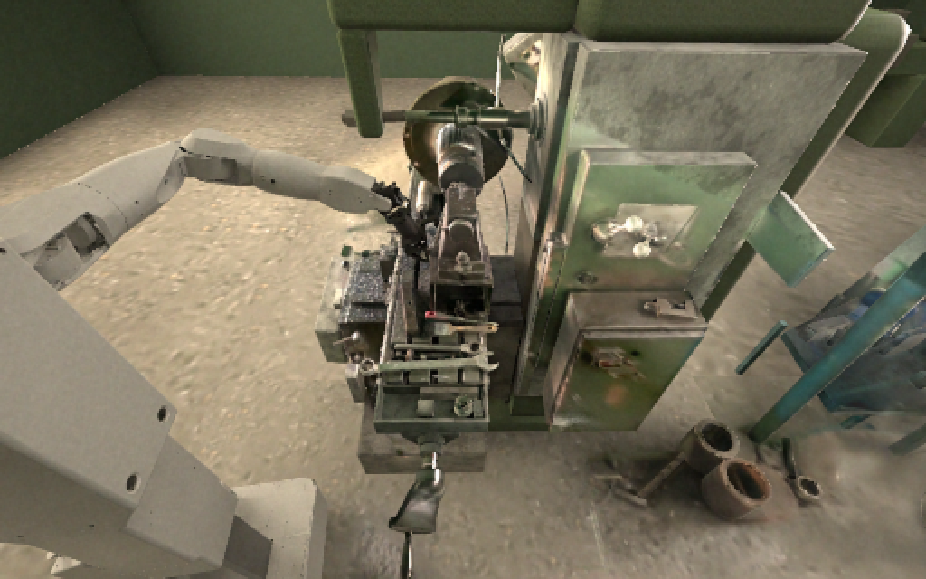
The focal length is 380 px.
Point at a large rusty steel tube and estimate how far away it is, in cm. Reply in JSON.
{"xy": [738, 500], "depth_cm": 145.9}
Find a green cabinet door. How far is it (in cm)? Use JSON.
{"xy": [615, 391], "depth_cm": 119.3}
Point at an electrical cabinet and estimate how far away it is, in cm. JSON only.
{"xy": [595, 306], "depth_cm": 106.2}
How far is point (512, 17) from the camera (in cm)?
78.8
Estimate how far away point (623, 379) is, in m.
1.14
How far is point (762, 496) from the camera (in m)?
1.47
